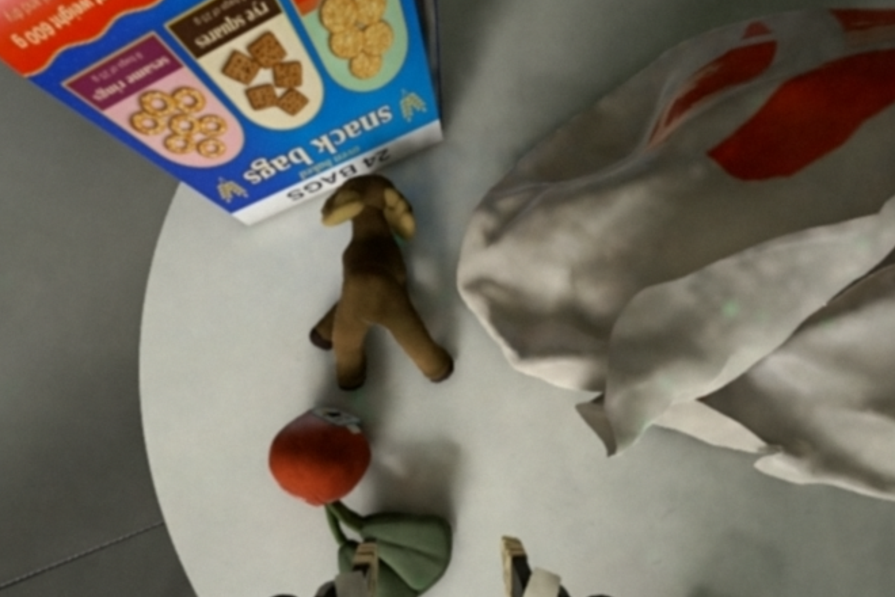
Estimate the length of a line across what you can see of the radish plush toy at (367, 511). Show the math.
Real size ≈ 16.9 cm
Opposite edges: (298, 415), (425, 591)
Size in pixels = √((425 − 298)² + (591 − 415)²) = 217 px
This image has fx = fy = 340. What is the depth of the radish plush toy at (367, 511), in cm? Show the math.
Depth = focal length × real size / size in pixels = 340 × 16.9 / 217 = 26.5 cm
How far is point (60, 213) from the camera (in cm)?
48.4
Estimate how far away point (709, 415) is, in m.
0.241
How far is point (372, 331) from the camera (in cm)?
34.1
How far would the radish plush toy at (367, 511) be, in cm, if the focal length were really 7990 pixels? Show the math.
Depth = focal length × real size / size in pixels = 7990 × 16.9 / 217 = 622.3 cm
